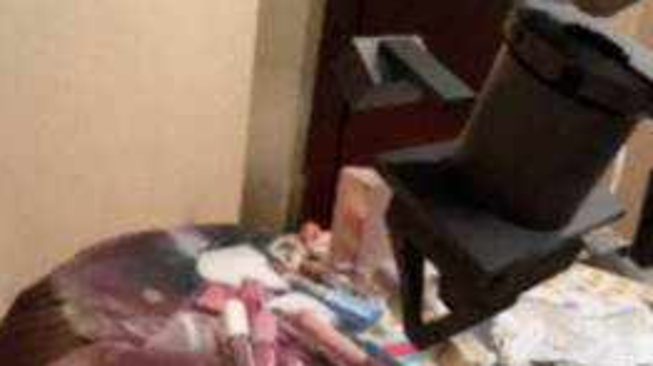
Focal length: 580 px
Question: For the lip gloss at (235, 347) and the spot at (559, 150), which is farther from the camera?
Answer: lip gloss at (235, 347)

Question: checking depth order, the spot at (160, 133) or the spot at (210, 205) nearer the camera?
Answer: spot at (160, 133)

Question: I want to know how far the spot at (240, 344) is from the camera. [centimeters] Digits only.
Answer: 36.6

Question: The spot at (98, 18) closer than 88 cm to the lens? Return a boolean.
Answer: false

Question: which is nearer, the spot at (118, 160) or the spot at (58, 277)
Answer: spot at (58, 277)

